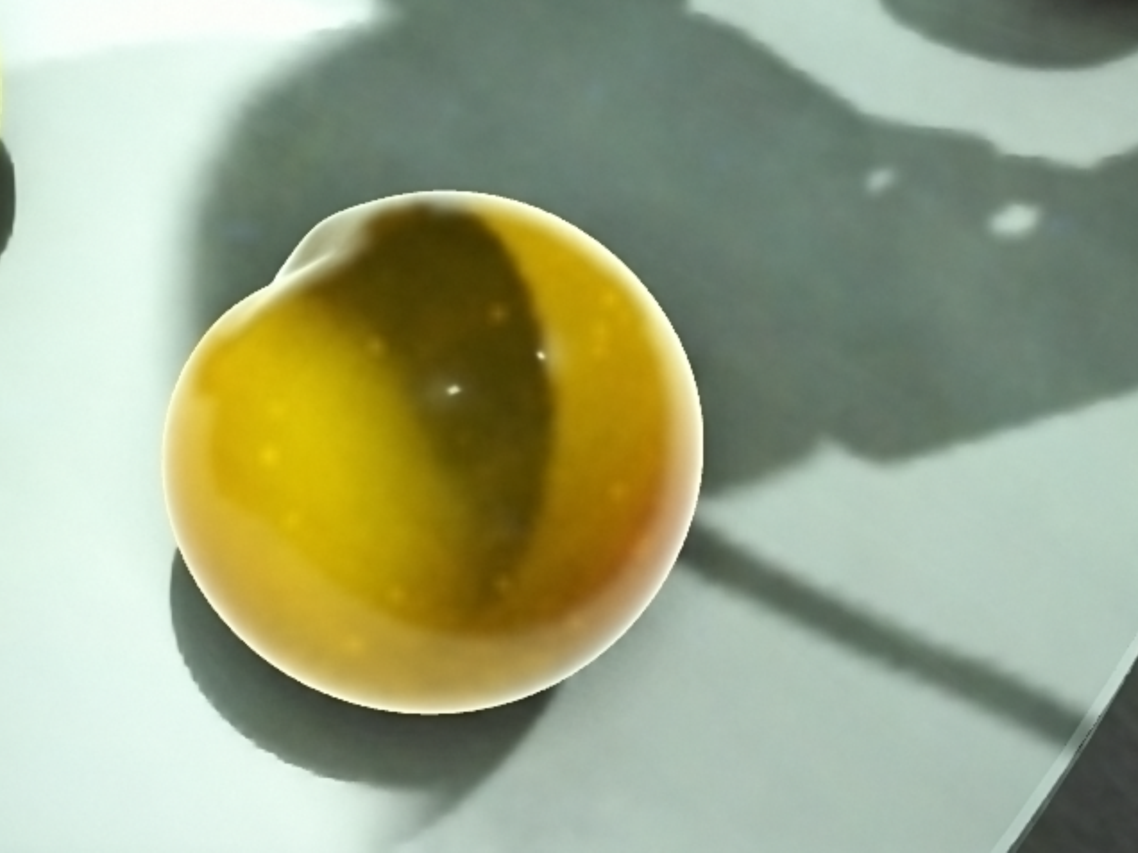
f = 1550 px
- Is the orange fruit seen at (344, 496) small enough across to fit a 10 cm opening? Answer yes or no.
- Yes
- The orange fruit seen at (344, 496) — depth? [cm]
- 14.8 cm
